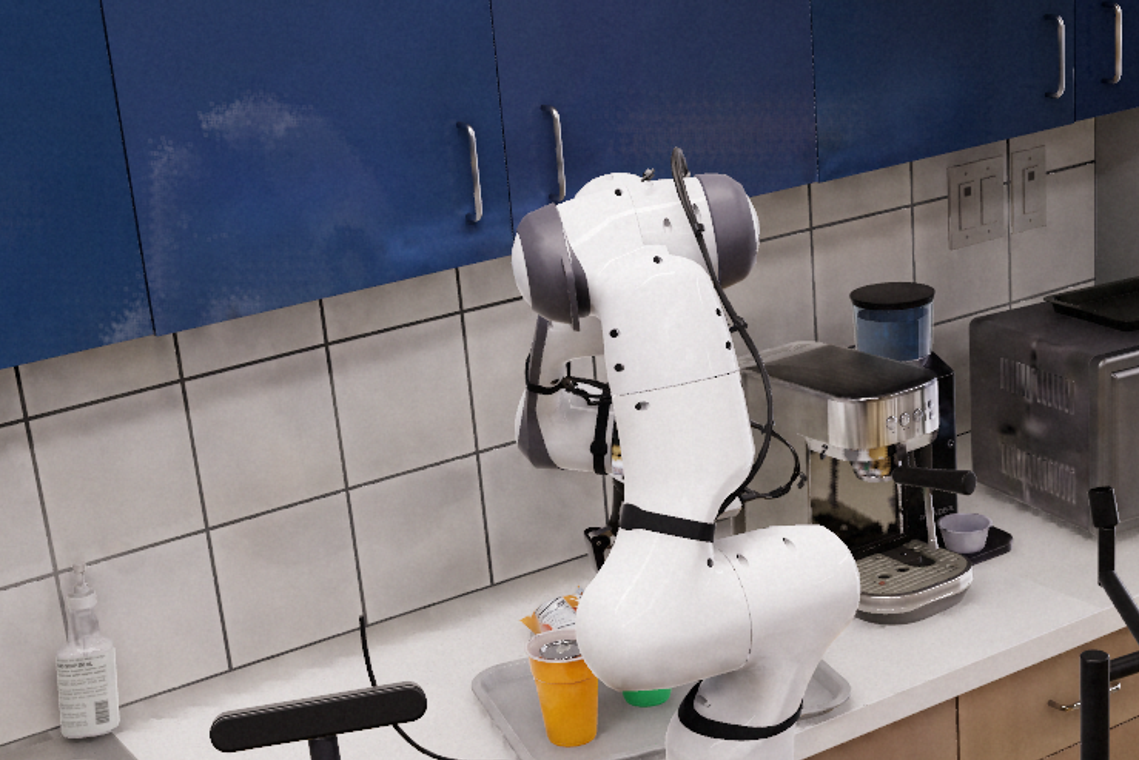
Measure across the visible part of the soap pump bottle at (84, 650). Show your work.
Physical size ≈ 22.5 cm
Edge pixels: (79, 559), (90, 736)
Size in the image = √((90 − 79)² + (736 − 559)²) = 177 px
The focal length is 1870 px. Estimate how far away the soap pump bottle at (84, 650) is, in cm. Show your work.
Distance from the camera = focal length × physical size ÷ size in the image = 1870 × 22.5 ÷ 177 = 237.7 cm
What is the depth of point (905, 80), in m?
2.363
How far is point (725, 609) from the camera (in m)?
1.538
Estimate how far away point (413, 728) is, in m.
2.273
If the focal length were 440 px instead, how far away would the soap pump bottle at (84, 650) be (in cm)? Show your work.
Distance from the camera = focal length × physical size ÷ size in the image = 440 × 22.5 ÷ 177 = 55.9 cm
